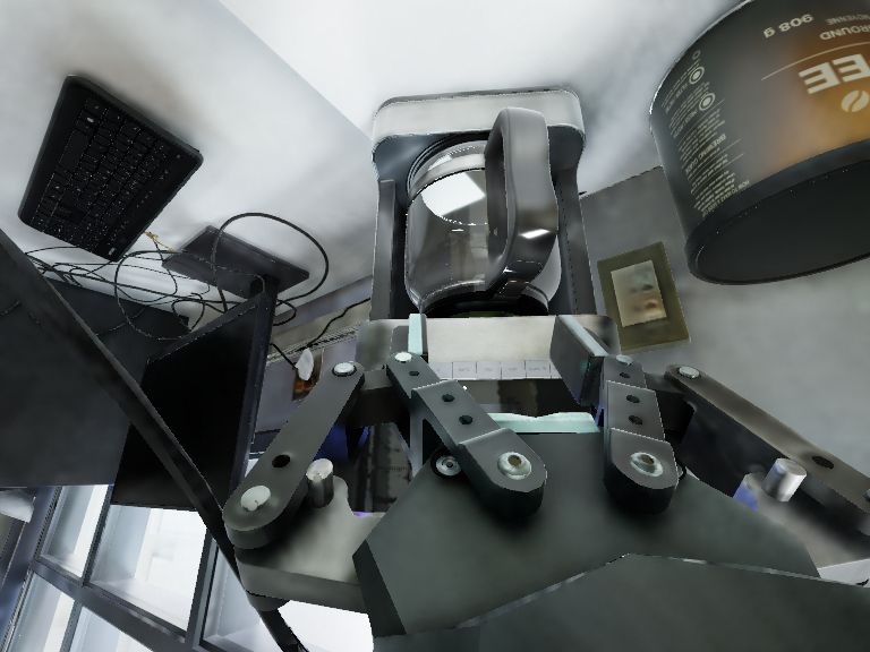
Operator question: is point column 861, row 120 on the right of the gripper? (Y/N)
Y
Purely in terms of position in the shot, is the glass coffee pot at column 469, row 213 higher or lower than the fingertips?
higher
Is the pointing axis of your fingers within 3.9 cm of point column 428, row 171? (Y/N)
N
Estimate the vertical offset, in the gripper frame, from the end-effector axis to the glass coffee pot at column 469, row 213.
2.8 cm up
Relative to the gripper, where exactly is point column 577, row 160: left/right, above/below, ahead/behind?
12.1 cm right / 6.5 cm up / 23.7 cm forward
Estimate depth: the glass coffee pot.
~30.3 cm
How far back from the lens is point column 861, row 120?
~22.2 cm
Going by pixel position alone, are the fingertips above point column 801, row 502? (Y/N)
Y
